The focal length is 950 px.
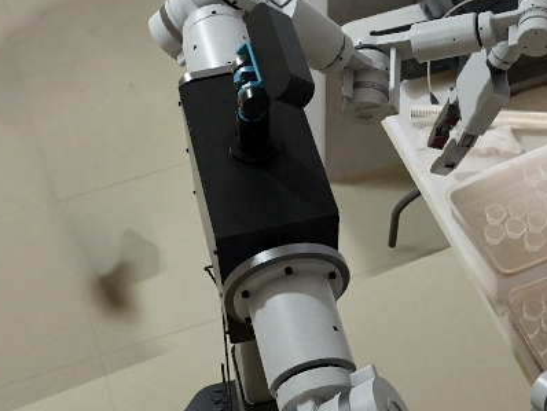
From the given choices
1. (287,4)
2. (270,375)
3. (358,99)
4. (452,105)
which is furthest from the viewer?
(452,105)

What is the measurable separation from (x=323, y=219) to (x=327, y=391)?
226 mm

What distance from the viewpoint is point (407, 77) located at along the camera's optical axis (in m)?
2.290

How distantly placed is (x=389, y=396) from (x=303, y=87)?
384 millimetres

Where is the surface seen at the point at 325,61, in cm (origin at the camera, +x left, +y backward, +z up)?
(-9.2, -171.3, 25.9)

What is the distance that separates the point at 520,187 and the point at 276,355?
1122 millimetres

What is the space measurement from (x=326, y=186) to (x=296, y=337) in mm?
213

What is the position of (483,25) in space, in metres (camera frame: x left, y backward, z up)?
(-0.379, -1.733, 0.326)

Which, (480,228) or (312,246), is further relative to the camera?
(480,228)

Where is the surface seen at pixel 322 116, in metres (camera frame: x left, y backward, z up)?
(-0.148, -2.886, 0.270)

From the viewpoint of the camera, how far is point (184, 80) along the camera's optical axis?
1.420 m

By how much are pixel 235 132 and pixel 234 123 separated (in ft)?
0.098

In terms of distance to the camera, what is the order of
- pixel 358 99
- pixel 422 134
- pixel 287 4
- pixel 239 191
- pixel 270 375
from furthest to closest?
pixel 422 134 > pixel 358 99 > pixel 287 4 > pixel 239 191 > pixel 270 375

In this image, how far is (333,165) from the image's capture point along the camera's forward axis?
3.049 meters

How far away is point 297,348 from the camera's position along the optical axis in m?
1.167

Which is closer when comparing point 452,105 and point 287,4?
point 287,4

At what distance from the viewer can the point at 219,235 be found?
1221 millimetres

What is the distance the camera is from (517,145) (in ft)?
7.151

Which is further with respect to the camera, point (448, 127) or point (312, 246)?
point (448, 127)

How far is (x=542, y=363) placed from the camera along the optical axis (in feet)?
5.896

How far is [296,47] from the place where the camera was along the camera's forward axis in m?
1.181

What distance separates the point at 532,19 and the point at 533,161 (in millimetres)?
517

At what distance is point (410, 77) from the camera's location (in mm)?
2290
